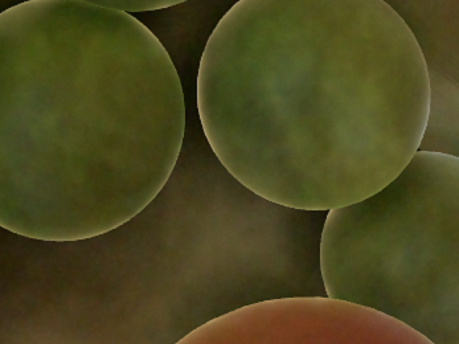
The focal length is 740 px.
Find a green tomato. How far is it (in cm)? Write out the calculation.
Pixel: (286, 86)
Opposite edges: (197, 93), (429, 93)
Size in the image = 429 - 197 = 232 px
True size ≈ 3.3 cm
Distance from the camera = focal length · true size / size in the image = 740 · 3.3 / 232 = 10.5 cm
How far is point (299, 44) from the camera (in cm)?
9.8
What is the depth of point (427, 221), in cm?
11.8
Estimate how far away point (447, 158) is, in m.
0.128
